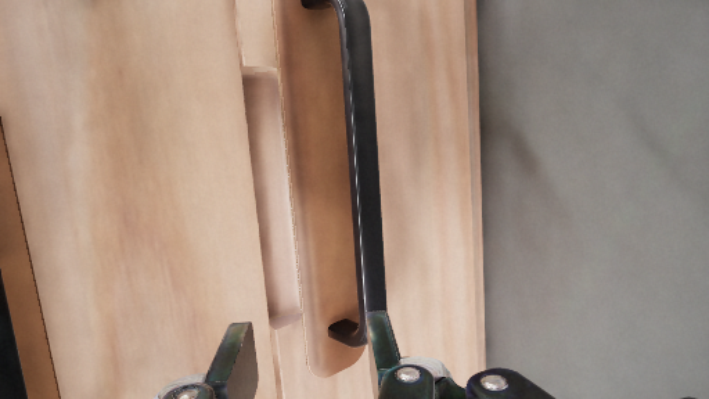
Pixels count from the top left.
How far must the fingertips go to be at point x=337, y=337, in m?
0.087 m
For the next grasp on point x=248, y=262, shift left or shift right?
left
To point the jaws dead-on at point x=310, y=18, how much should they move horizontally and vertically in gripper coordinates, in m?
0.003 m to the left / 0.116 m up
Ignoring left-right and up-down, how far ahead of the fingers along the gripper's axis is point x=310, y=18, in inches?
3.6 in
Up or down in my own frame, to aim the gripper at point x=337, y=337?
down
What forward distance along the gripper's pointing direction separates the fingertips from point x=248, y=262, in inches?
2.7 in
